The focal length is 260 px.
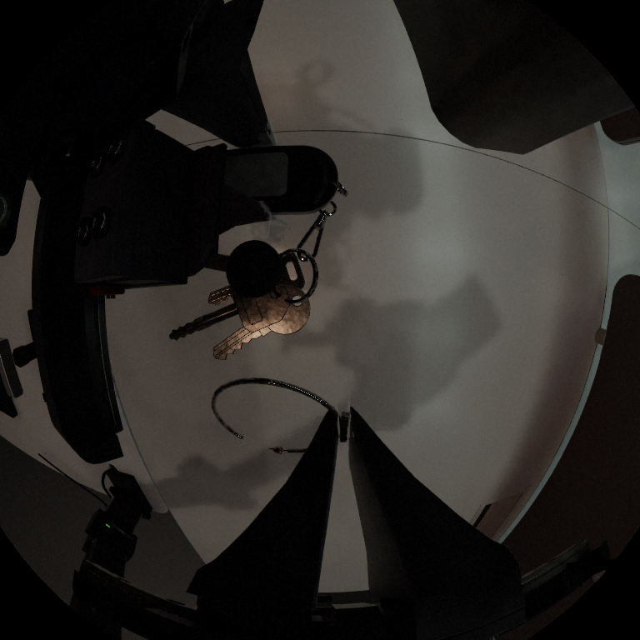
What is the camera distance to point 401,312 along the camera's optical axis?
237 mm

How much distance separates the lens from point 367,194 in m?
0.21

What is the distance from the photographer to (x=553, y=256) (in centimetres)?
21.9

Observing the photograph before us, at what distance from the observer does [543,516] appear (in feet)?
0.86

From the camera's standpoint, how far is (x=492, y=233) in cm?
21.7

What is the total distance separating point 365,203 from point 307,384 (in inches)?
7.07

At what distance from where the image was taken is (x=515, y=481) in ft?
1.00

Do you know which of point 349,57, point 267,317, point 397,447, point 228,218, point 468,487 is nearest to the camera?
point 228,218

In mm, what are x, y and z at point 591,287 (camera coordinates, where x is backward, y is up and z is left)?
(-225, 46, -382)

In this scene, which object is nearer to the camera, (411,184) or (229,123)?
(229,123)

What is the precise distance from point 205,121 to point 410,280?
0.20 metres

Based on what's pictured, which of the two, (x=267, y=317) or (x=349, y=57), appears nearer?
(x=267, y=317)

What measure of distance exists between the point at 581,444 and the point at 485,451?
19.9 centimetres

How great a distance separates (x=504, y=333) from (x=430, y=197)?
0.551 ft

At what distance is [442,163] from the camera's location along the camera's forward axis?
202 millimetres

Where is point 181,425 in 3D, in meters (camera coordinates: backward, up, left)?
(-0.273, -0.129, 0.170)

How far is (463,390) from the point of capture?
25.8 cm
